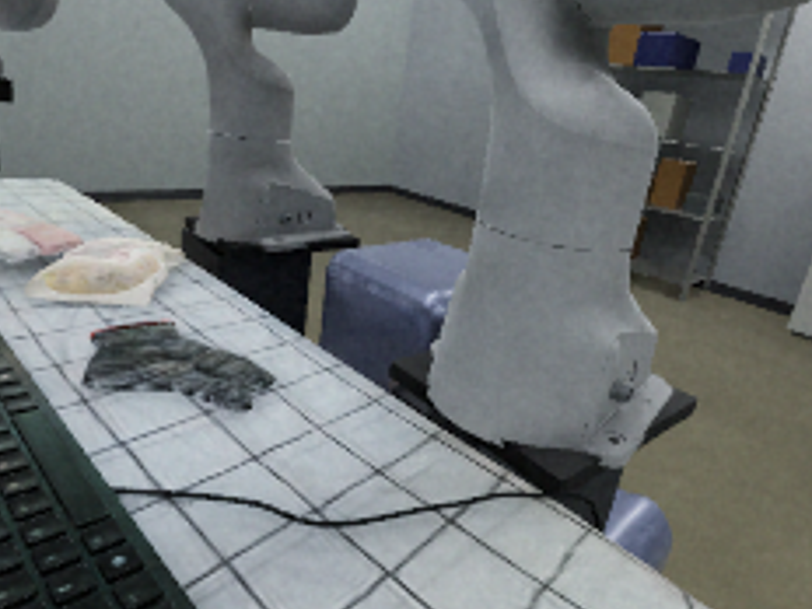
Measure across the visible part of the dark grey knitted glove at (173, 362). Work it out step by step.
Physical size: about 14.4 cm
Endpoints: (95, 349), (276, 379)
Apparent size = sqrt((276 - 95)^2 + (379 - 349)^2) = 183 px
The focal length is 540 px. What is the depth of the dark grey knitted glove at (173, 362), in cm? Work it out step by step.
Depth = focal length * physical size / apparent size = 540 * 14.4 / 183 = 42.5 cm
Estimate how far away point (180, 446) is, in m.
0.335
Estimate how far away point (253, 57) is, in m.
0.681
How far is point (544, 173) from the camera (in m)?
0.331
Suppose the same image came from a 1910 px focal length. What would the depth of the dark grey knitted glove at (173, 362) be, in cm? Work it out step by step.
Depth = focal length * physical size / apparent size = 1910 * 14.4 / 183 = 150.3 cm
